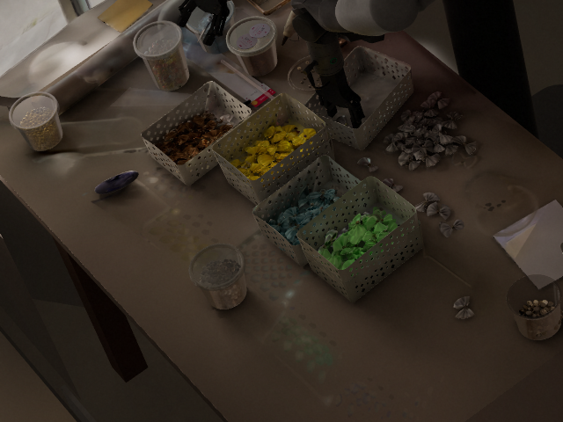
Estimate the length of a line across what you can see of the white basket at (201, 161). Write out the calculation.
True size ≈ 19.2 cm
Edges: (159, 163), (240, 101)
Size in pixels = √((240 − 159)² + (163 − 101)²) = 102 px
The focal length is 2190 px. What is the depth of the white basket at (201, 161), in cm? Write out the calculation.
Distance from the camera = focal length × true size ÷ size in pixels = 2190 × 19.2 ÷ 102 = 412.2 cm
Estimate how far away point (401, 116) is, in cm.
407.3
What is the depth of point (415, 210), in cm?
379.9
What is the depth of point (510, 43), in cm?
413.9
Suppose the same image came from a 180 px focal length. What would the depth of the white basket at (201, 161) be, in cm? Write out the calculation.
Distance from the camera = focal length × true size ÷ size in pixels = 180 × 19.2 ÷ 102 = 33.9 cm
